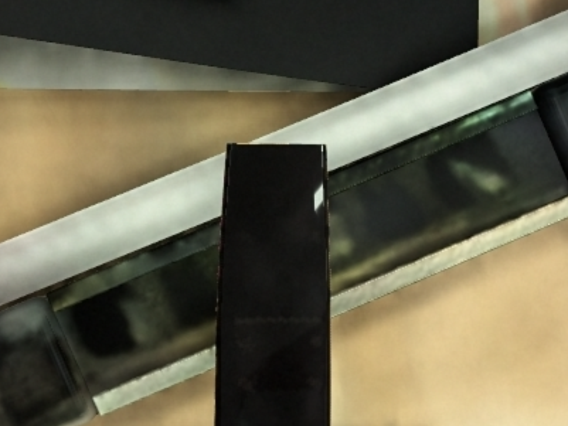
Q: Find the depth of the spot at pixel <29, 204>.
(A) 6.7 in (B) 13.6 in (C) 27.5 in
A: A
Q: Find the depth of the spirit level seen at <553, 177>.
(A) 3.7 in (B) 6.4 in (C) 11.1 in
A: B
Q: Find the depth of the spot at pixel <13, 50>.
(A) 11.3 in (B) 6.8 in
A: B
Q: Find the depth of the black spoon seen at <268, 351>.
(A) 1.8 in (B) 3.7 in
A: B
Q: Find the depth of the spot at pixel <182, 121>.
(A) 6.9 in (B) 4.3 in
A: A
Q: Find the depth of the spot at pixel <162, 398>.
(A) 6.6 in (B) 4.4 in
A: A
